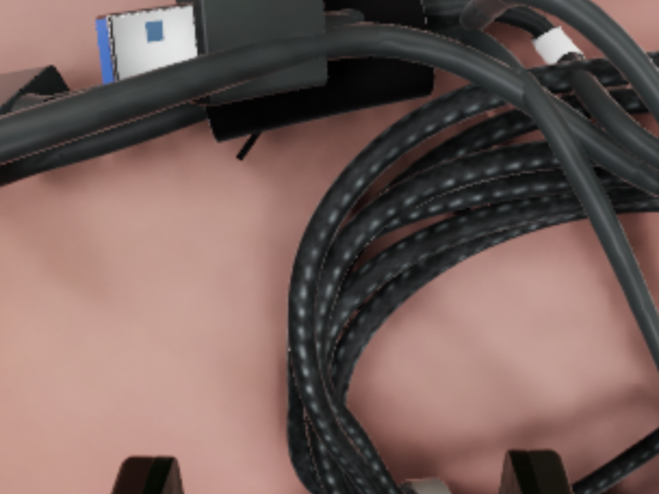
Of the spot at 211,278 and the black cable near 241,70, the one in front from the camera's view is the black cable near 241,70.
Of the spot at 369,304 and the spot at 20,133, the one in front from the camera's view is the spot at 20,133.
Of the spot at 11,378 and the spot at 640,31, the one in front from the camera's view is the spot at 640,31.
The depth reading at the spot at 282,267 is 0.130 m.
